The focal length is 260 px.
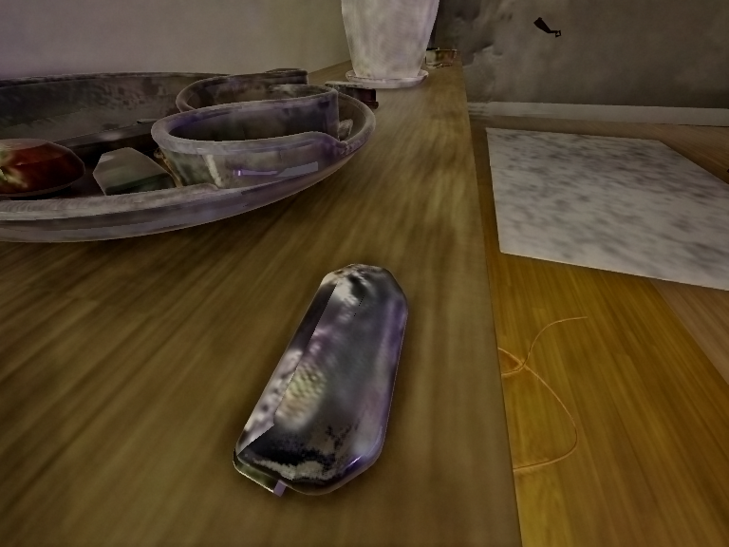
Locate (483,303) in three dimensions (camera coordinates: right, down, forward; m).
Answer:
(0.048, 0.012, 0.107)

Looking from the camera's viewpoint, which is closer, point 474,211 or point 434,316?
point 434,316

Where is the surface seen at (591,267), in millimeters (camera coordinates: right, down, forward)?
(1070, -29, 1244)

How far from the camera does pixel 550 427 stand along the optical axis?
753 millimetres

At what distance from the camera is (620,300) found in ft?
3.607

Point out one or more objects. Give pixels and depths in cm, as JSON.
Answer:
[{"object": "small shiny oblong block", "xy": [302, 420], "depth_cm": 6.1}]

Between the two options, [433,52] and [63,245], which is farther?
[433,52]

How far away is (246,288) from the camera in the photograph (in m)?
0.114

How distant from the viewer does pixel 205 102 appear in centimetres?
19.2

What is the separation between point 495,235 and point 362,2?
1281 mm

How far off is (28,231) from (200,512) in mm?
108

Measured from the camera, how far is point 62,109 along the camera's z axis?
0.709 ft

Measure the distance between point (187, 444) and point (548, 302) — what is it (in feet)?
4.279

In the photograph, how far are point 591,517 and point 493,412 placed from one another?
901mm

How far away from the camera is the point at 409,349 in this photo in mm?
92

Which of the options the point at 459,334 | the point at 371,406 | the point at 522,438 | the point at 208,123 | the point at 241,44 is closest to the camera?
the point at 371,406

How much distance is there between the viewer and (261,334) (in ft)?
0.317

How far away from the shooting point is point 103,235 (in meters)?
0.099
